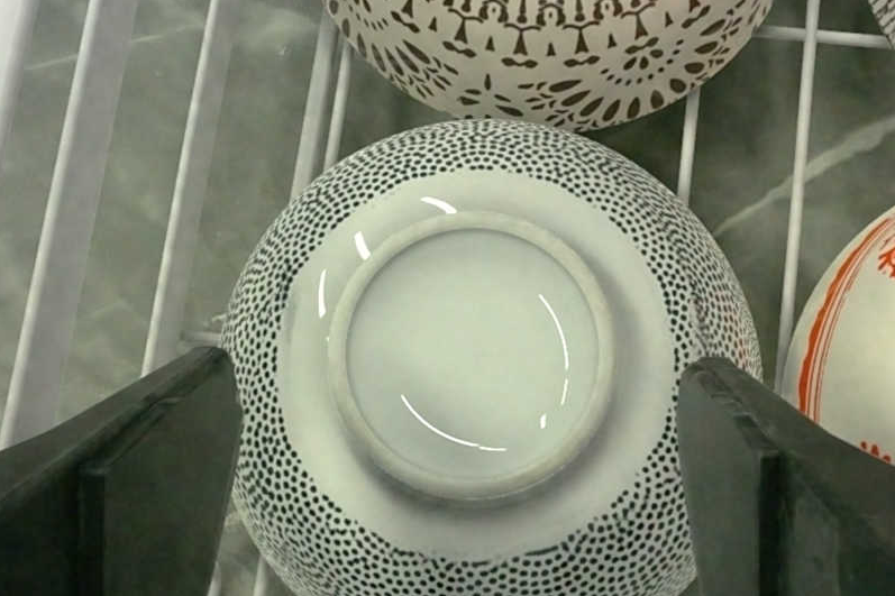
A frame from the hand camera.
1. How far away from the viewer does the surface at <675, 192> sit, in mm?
288 mm
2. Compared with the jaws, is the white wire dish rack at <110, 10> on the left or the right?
Left
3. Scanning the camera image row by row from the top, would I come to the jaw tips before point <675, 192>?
No
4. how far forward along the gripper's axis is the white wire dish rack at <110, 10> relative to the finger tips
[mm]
68 mm
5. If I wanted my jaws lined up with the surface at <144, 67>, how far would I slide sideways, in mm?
Left: 96 mm
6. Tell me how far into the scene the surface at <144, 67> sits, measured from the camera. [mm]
298 mm
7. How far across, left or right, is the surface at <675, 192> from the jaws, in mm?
Right: 50 mm
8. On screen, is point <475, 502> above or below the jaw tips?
Below
